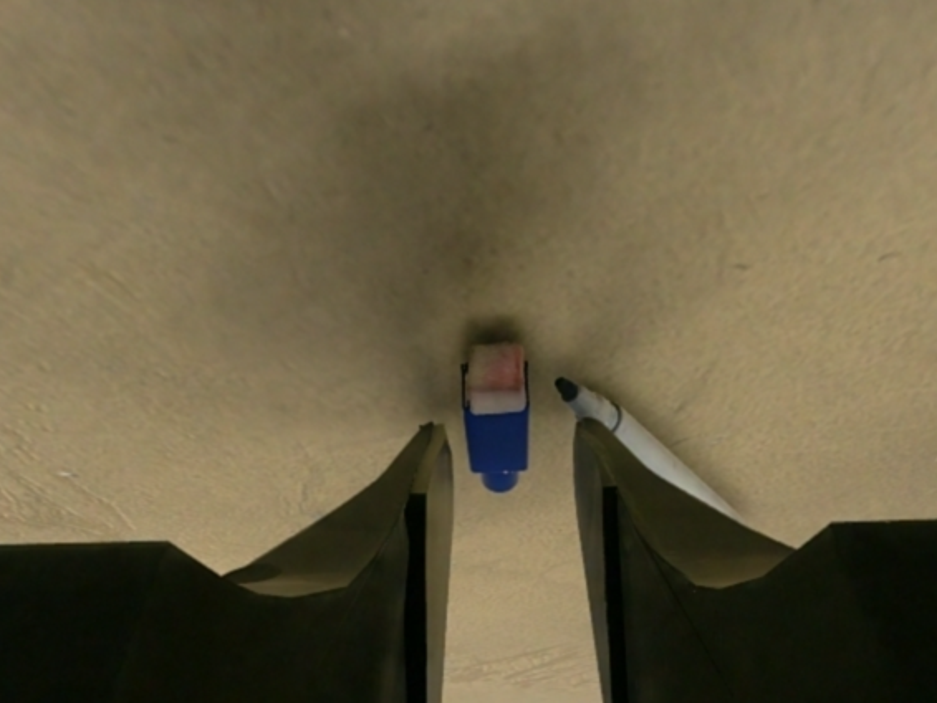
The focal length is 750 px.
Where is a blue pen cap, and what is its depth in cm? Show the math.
Location: (500, 454)
Endpoints: (463, 418), (529, 415)
Apparent span = √((529 - 463)² + (418 - 415)²) = 66 px
Physical span ≈ 1.2 cm
Distance = focal length × physical span / apparent span = 750 × 1.2 / 66 = 13.6 cm
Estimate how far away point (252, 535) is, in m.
0.203
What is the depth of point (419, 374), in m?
0.149
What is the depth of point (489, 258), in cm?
12.5
